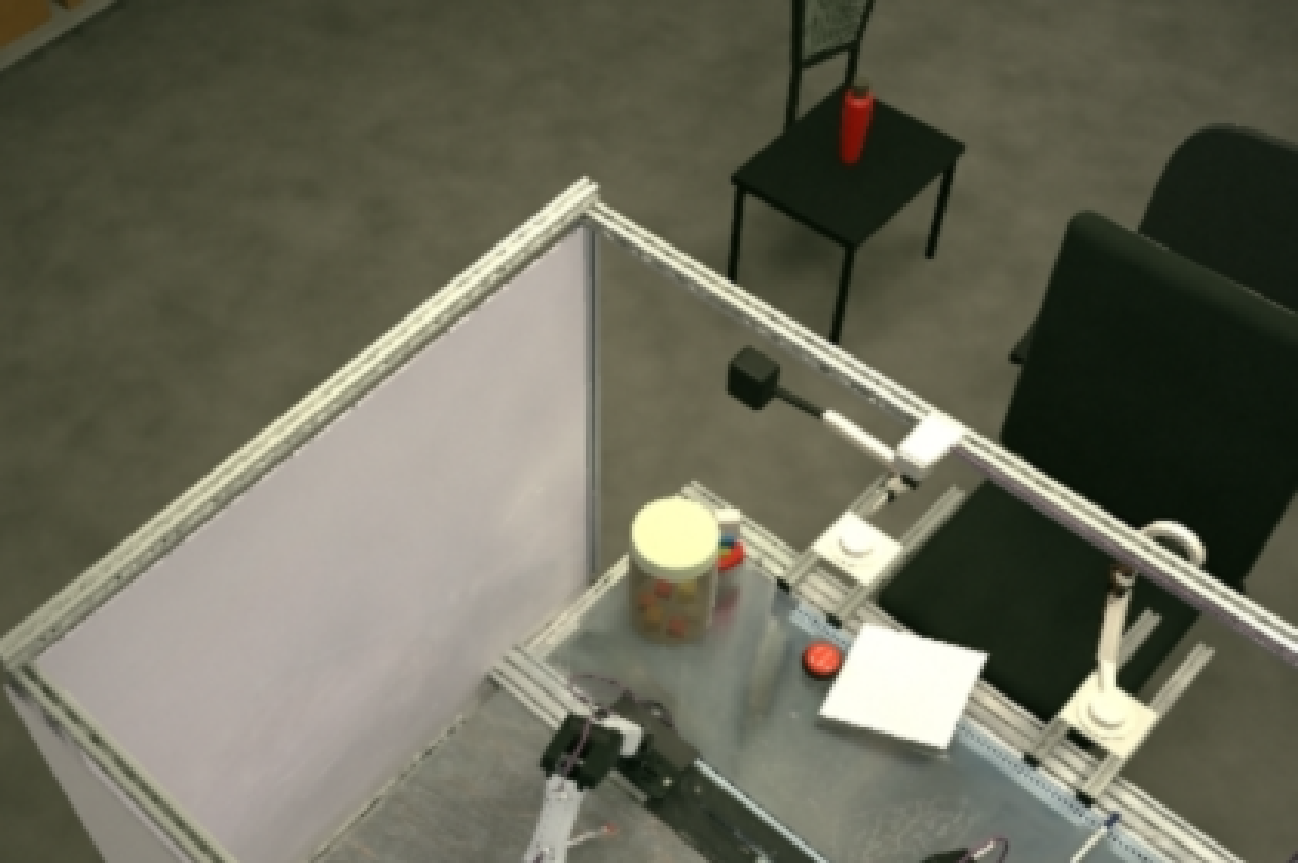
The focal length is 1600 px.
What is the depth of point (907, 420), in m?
2.091
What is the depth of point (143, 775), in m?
1.803
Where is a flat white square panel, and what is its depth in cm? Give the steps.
Position in the image: (889, 698)
Edges: (841, 669), (964, 702)
Size in the image = √((964 − 841)² + (702 − 669)²) = 127 px
Physical size ≈ 22.3 cm
Depth = focal length × physical size / size in the image = 1600 × 22.3 / 127 = 280.9 cm
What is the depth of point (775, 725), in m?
2.881
